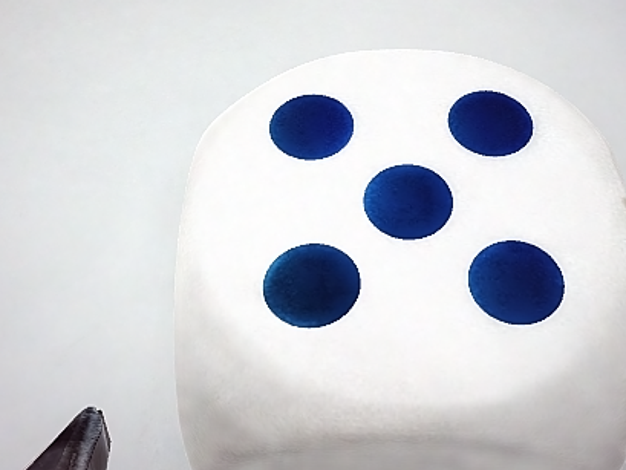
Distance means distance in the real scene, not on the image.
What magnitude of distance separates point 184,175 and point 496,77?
0.12 meters

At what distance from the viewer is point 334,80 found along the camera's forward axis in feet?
0.50

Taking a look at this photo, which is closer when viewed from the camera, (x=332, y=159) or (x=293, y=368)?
(x=293, y=368)

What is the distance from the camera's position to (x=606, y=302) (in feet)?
0.41

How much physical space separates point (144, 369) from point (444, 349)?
113 millimetres

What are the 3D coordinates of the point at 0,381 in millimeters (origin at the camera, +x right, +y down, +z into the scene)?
(-83, 39, 210)

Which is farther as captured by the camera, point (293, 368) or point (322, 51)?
point (322, 51)

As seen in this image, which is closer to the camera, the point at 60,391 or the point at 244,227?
the point at 244,227

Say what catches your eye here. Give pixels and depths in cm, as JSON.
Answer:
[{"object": "white die", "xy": [366, 340], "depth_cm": 12.2}]

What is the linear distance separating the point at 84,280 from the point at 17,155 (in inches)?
2.13

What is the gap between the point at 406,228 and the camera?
0.13 meters

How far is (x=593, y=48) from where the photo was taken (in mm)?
265

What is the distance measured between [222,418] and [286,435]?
1.2 cm

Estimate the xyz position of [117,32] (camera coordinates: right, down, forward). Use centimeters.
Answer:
(-6.9, -7.1, 27.9)

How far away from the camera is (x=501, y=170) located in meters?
0.14

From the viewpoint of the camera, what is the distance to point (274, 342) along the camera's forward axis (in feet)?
0.40

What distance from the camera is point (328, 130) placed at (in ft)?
0.48

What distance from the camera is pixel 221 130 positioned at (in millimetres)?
147
